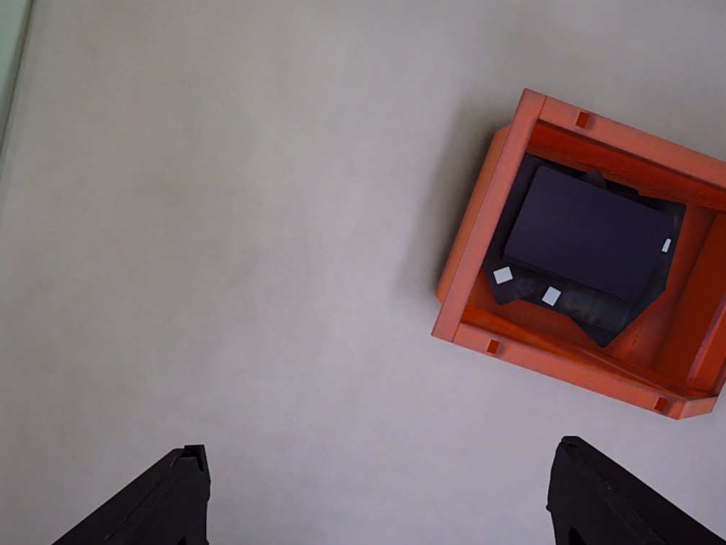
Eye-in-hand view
Query: What depth would a depth sensor at the camera report for point 620,462, in cm? Round it.
Result: 37 centimeters.
Query: whether the dark navy card at pixel 549,222 is farther from the viewer than point 639,132
Answer yes or no.
Result: Yes.
Query: please estimate depth for point 217,413
Report lengths in cm. Round it.
Result: 36 centimeters.
Query: Relative to the camera, is point 72,212 farther off than point 163,535? Answer yes or no.
Result: Yes.
